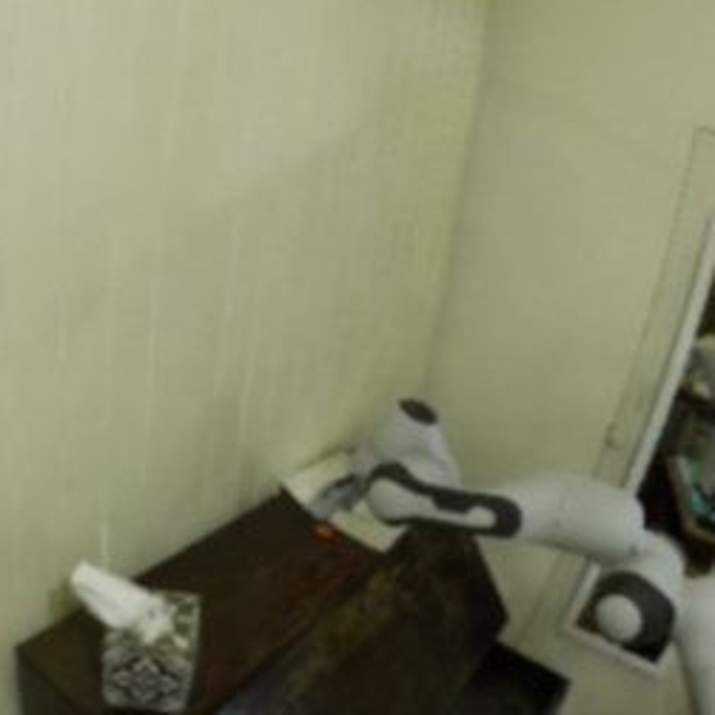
**What's the distance to the patterned tissue box located at x=129, y=676 from the camera position in mm?**
724 mm

**What's the distance to the spot at x=377, y=44 from the camera position in mm?**
1202 mm

**What's the distance to the spot at x=633, y=408 from the camera position in mm?**
1685 mm

**What's the distance to the white tissue located at x=95, y=582 from the camera position in mm?**
706 mm

**What's the distance to the spot at x=440, y=619 from the camera position in mm?**
1270 mm

**What's the distance to the spot at x=653, y=573 from the camera position in mm?**
806 mm

**Determine whether the spot at x=354, y=497 is positioned farther from the camera than the spot at x=55, y=394.**
yes

